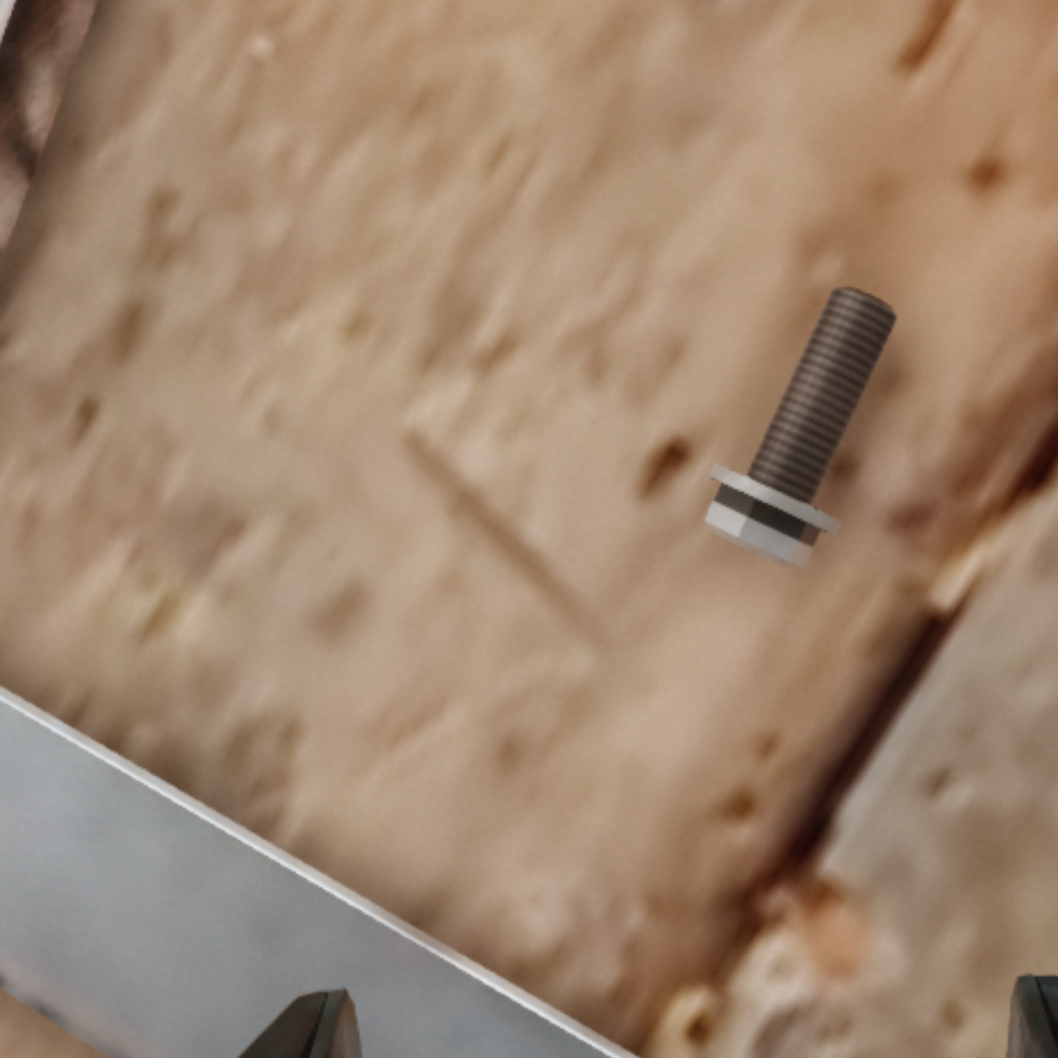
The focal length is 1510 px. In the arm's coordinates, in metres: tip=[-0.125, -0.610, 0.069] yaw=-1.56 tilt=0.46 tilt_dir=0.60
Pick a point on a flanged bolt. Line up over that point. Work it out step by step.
Flanged bolt: pixel (858, 319)
Where the gripper would land: (822, 820)
Gap right in the image ≈ 0.007 m
Gap up in the image ≈ 0.049 m
Image right, in the arm's axes = (cos(yaw), sin(yaw)) = (cos(-1.56), sin(-1.56)) = (0.011, -1.000)
Image up, in the arm's axes = (-sin(yaw), cos(yaw)) = (1.000, 0.011)
Move = gap right * image right + gap up * image up = 0.007 * (0.011, -1.000) + 0.049 * (1.000, 0.011) = (0.049, -0.006) m
Target = tip + move = (-0.125, -0.610) + (0.049, -0.006) = (-0.076, -0.616) m
Length of the move = sqrt(0.049^2 + (-0.006)^2) = 0.049 m
Already lined up (within 0.02 m)? 0.049 >= 0.02, so no
